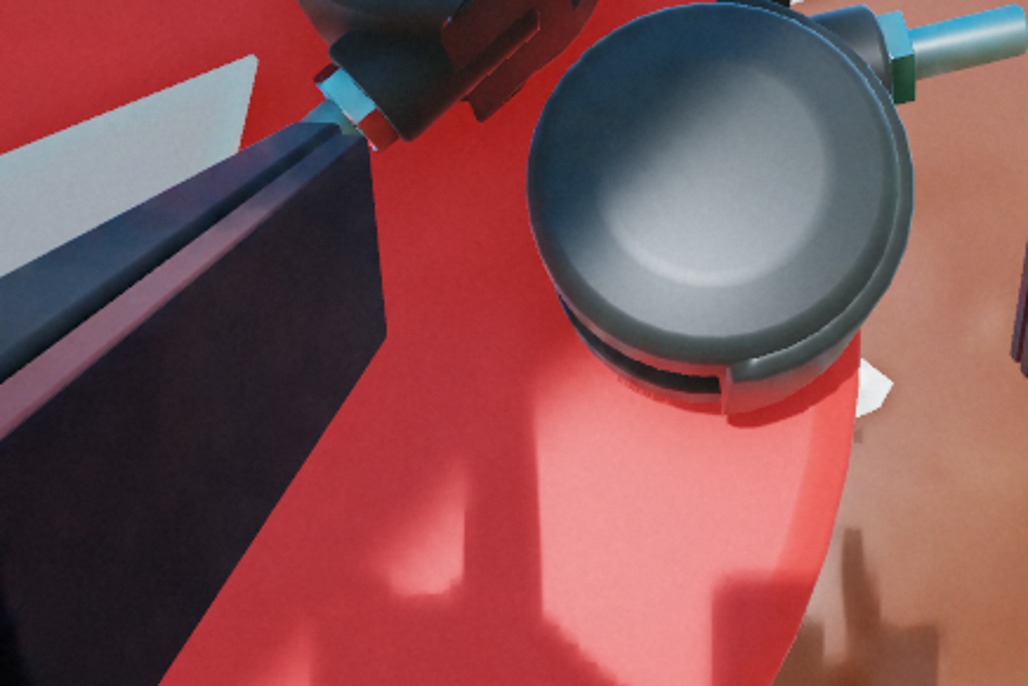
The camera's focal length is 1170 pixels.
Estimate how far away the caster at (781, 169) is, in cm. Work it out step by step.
Real span ~ 5.0 cm
Opposite edges: (582, 54), (907, 242)
Span in pixels = sqrt((907 - 582)**2 + (242 - 54)**2) = 375 px
Distance = focal length * real span / span in pixels = 1170 * 5.0 / 375 = 15.6 cm
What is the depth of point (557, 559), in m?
0.188
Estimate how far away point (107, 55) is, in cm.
20.1
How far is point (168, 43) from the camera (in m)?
0.201
